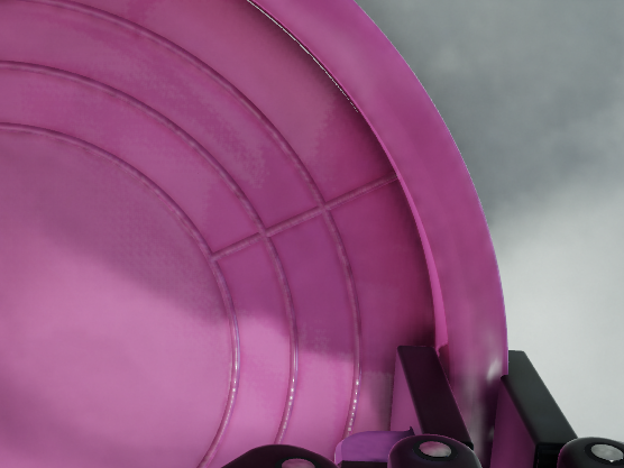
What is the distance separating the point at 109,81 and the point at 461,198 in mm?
63

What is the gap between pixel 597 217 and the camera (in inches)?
8.12

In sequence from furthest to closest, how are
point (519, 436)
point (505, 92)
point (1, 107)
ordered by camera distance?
point (505, 92), point (1, 107), point (519, 436)

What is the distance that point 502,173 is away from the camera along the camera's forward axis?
203 millimetres

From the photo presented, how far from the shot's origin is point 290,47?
0.516 feet

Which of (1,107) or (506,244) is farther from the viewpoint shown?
(506,244)

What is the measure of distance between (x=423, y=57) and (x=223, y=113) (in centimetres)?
5.5

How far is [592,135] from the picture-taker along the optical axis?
0.661 ft

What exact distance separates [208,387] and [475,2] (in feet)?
0.31

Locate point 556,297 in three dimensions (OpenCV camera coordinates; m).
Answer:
(0.055, 0.014, 0.211)

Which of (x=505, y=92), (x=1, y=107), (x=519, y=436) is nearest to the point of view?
(x=519, y=436)

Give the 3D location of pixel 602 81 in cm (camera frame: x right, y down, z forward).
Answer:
(6.1, -3.2, 19.8)

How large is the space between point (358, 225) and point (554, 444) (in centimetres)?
5.2

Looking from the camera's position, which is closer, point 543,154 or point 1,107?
point 1,107

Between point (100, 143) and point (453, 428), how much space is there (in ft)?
0.25

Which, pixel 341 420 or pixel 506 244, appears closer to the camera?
pixel 341 420

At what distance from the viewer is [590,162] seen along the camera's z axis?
7.99 inches

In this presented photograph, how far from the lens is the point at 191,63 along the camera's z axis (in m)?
0.16

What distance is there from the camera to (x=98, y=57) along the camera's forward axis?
0.523 ft

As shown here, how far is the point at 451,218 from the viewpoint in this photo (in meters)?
0.15

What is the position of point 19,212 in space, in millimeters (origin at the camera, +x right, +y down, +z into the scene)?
(-52, -4, 167)

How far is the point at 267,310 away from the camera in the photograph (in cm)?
17.1
